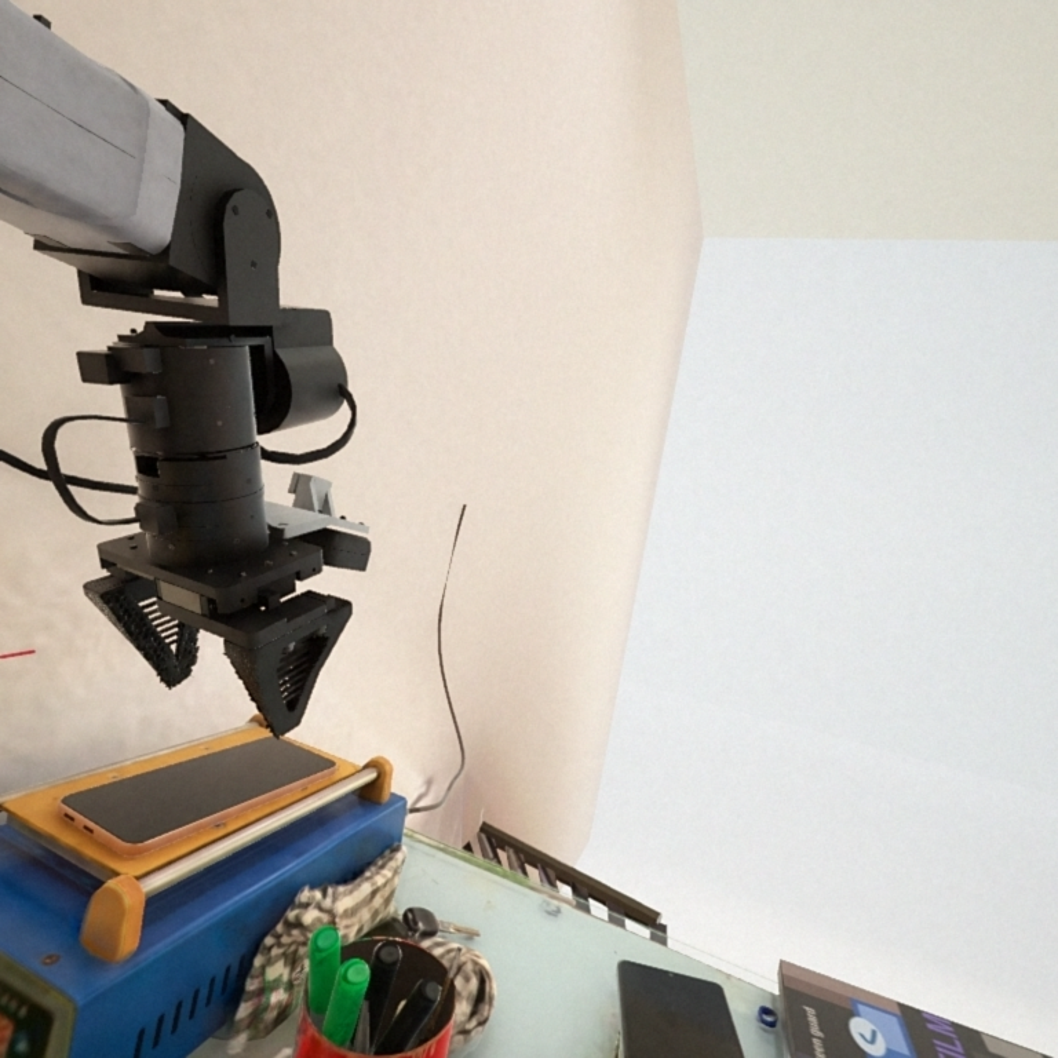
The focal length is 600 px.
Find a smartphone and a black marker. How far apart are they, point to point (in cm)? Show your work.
Smartphone: pixel (188, 802), depth ≈ 36.8 cm
Black marker: pixel (396, 1044), depth ≈ 23.9 cm
Gap across the image ≈ 16.0 cm
Depth gap = 36.8 - 23.9 = 12.9 cm
Straight-line distance = sqrt(gap across the image^2 + depth gap^2) = sqrt(16.0^2 + 12.9^2) = 20.6 cm
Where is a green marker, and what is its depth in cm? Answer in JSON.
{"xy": [346, 1007], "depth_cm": 23.4}
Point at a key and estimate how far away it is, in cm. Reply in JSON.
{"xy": [409, 925], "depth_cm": 44.8}
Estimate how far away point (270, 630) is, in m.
0.28
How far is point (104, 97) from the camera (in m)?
0.20
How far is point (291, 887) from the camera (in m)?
0.38
